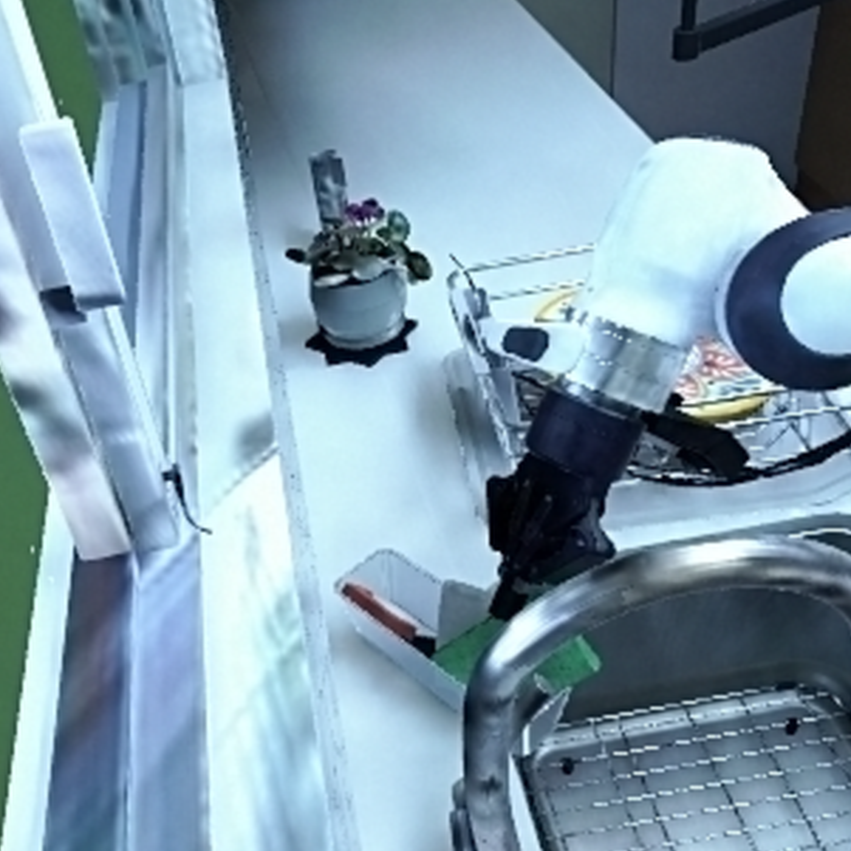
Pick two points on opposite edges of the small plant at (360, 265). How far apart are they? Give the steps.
True size ~ 16.5 cm
Edge pixels: (336, 218), (395, 335)
Size in the image = sqrt((395 - 336)**2 + (335 - 218)**2) = 131 px
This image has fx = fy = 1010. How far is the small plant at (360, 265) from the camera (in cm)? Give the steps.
Distance = focal length * true size / size in the image = 1010 * 16.5 / 131 = 127.2 cm
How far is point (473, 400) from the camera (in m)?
1.190
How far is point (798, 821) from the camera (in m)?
0.973
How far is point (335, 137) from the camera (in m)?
1.848
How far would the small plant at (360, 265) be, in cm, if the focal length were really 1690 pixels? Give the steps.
Distance = focal length * true size / size in the image = 1690 * 16.5 / 131 = 212.9 cm
